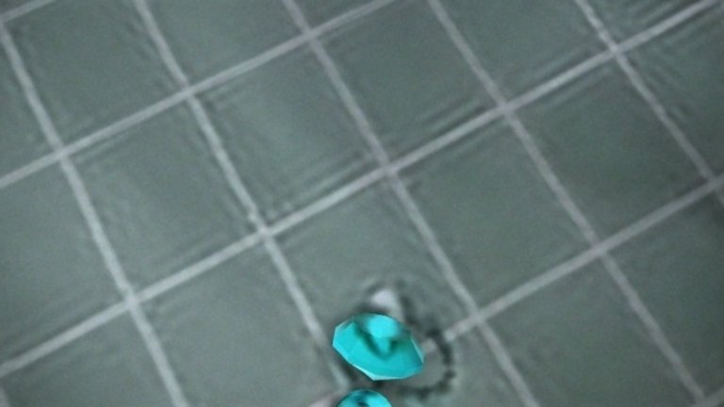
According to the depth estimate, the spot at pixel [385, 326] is 19.2 cm from the camera.
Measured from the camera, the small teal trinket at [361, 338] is 18.5 cm away.
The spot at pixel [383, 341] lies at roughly 18.4 cm from the camera.
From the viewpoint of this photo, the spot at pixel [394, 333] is 19.0 cm away.
